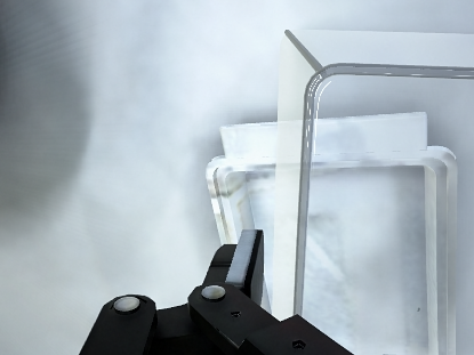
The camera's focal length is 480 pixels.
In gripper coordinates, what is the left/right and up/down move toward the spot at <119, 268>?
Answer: The sideways and vertical offset from the gripper's axis to the spot at <119, 268> is 131 millimetres to the left and 59 millimetres down.
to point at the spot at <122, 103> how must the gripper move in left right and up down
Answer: Move 114 millimetres to the left and 36 millimetres up to align with the spot at <122, 103>.
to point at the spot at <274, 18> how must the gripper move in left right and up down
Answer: Just 43 millimetres to the left and 72 millimetres up.
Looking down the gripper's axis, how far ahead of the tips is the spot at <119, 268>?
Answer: The spot at <119, 268>: 79 millimetres.
